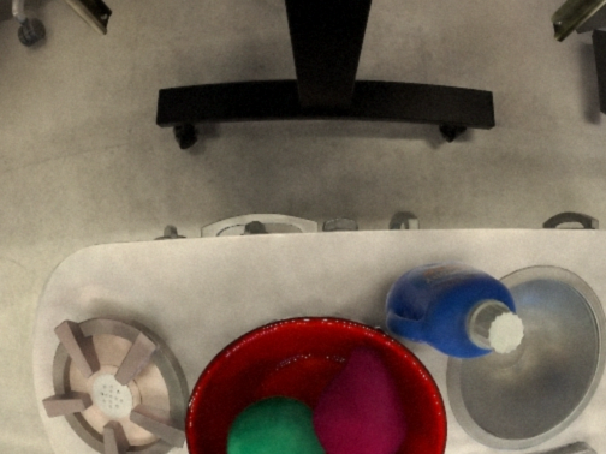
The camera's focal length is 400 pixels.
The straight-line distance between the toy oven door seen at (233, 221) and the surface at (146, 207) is 41.2 cm.
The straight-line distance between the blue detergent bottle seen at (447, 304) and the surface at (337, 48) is 34.7 cm.
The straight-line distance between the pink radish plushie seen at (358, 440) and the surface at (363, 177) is 57.2 cm.
